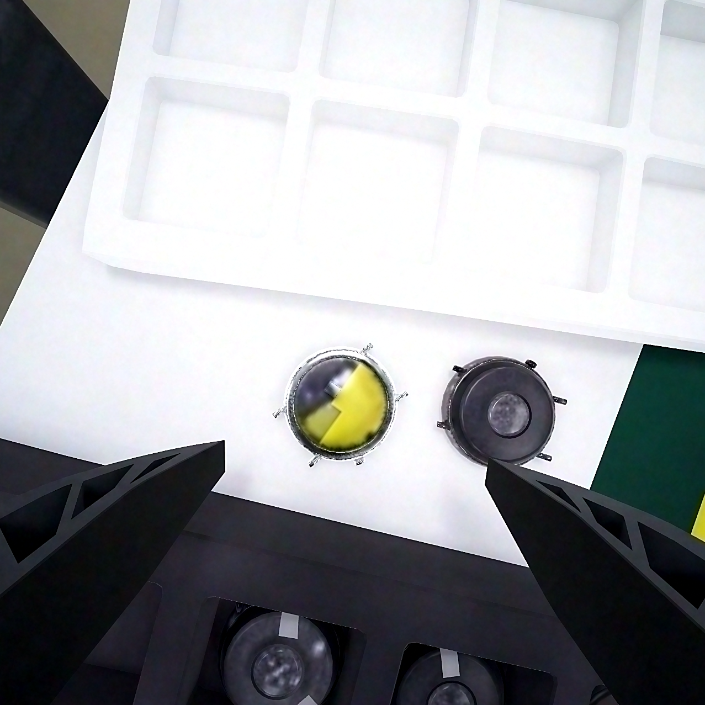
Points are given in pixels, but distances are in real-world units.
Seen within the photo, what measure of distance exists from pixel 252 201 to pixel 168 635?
7.22 inches

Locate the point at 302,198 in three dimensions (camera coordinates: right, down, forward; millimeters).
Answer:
(-24, -73, 162)

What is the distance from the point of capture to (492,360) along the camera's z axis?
0.17 meters

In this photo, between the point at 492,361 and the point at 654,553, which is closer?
the point at 654,553

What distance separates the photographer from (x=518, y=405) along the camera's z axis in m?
0.16

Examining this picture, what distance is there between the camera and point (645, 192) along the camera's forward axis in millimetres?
171

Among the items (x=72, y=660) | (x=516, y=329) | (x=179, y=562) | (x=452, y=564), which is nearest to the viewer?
(x=72, y=660)

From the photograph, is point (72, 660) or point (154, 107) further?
point (154, 107)

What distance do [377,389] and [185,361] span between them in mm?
97

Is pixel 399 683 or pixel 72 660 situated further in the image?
pixel 399 683

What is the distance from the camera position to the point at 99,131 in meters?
0.18

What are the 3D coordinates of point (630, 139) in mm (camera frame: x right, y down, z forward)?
(125, -96, 154)

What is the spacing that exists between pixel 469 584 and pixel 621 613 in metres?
0.09

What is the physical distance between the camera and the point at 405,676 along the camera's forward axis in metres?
0.14

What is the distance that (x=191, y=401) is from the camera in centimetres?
17.2

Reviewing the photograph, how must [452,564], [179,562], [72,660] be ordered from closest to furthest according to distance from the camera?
[72,660] → [179,562] → [452,564]

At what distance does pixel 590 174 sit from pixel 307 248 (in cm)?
14.4

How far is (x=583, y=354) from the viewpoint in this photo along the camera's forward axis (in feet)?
0.59

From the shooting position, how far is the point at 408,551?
0.16 metres

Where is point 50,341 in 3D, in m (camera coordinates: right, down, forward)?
(-0.150, -0.005, 0.171)

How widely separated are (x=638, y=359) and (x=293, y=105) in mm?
212

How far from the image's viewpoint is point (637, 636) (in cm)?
5.9

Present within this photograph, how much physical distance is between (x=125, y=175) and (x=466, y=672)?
26.0 cm
